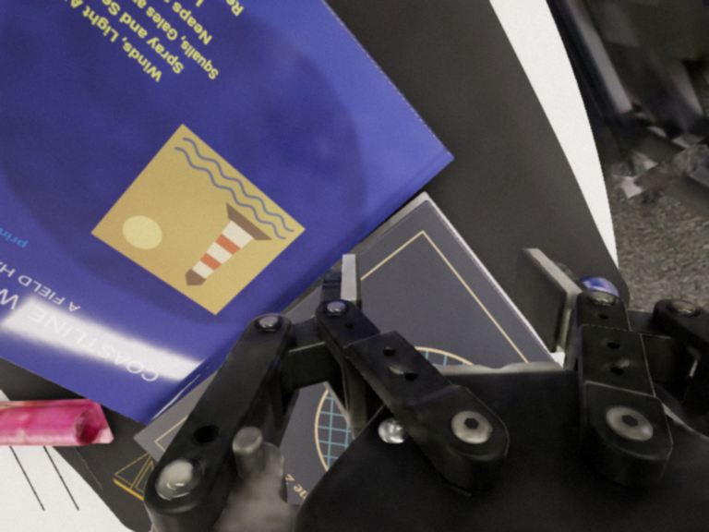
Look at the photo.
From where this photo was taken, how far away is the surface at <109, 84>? 17.8 cm.
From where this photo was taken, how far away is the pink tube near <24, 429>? 30.6 cm.
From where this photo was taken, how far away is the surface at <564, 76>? 23.1 cm.
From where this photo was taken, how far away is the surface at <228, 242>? 22.3 cm.
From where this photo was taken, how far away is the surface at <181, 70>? 17.9 cm.
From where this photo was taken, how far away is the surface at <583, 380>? 8.3 cm.
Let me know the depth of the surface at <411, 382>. 8.3 cm.
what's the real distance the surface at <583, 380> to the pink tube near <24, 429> 37.3 cm.
